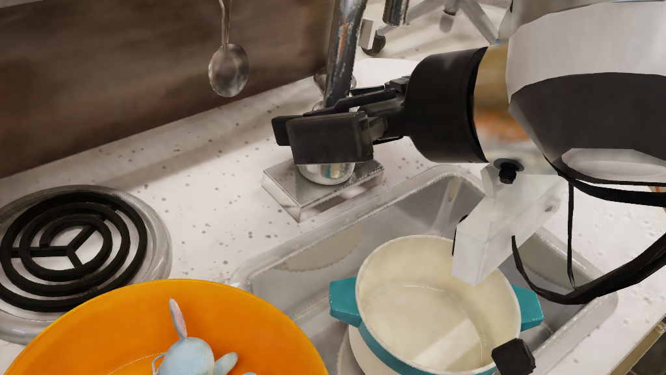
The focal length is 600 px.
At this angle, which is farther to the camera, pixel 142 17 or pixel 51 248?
pixel 142 17

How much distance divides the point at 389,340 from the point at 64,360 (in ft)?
0.816

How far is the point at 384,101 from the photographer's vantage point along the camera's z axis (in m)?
0.430

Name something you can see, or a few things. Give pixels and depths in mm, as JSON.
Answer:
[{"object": "blue orange plush toy", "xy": [187, 350], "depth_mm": 302}, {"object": "hanging metal utensil", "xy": [226, 62], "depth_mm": 460}]

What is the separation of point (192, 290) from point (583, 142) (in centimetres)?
21.9

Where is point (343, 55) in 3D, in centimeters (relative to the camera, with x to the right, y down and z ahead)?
(0.7, -9.1, 41.1)

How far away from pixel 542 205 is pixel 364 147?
13.8 centimetres

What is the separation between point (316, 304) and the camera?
49.6 centimetres

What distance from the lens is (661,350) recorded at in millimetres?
1000

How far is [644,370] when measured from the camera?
1013 millimetres

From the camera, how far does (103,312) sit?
1.056ft

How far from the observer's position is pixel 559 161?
0.255m

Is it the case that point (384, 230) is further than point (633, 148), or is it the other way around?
point (384, 230)

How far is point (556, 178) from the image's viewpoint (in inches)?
16.76

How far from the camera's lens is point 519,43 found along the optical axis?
23.8cm

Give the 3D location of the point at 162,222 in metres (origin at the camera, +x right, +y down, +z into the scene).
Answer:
(-0.123, 0.026, 0.434)

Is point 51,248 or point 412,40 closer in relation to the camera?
point 51,248

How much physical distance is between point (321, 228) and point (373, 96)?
0.370ft
